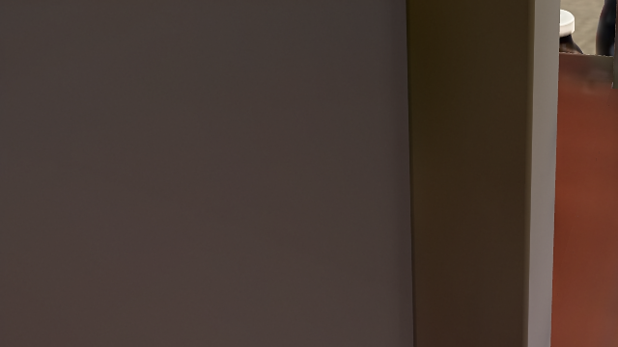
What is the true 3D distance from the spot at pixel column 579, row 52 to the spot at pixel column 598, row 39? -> Approx. 0.05 meters.
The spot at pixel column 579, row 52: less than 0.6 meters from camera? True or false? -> False.
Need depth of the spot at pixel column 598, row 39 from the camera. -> Approx. 1.33 meters.
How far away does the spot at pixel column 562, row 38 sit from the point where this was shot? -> Approx. 1.37 meters.
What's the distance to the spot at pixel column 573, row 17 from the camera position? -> Approx. 1.37 meters.
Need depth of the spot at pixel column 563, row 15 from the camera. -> Approx. 1.37 meters.
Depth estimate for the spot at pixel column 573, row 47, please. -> Approx. 1.38 meters.
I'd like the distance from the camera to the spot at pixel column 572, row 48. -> Approx. 1.37 meters.
